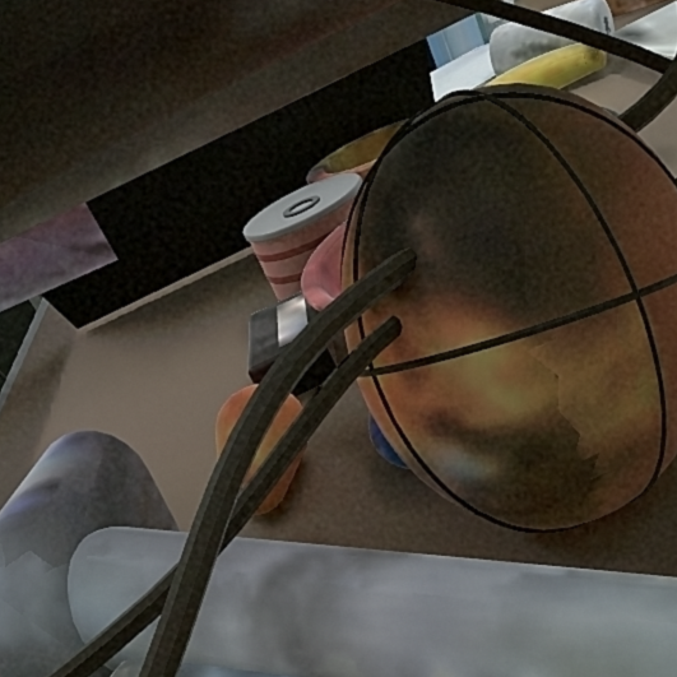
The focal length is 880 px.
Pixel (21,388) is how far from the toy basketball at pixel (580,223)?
That's roughly 492 mm.

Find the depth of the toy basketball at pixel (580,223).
The toy basketball at pixel (580,223) sits about 218 mm away.

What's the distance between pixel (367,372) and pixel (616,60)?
roughly 568 mm

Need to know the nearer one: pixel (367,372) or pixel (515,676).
Looks like pixel (515,676).

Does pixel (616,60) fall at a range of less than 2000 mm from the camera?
Yes.

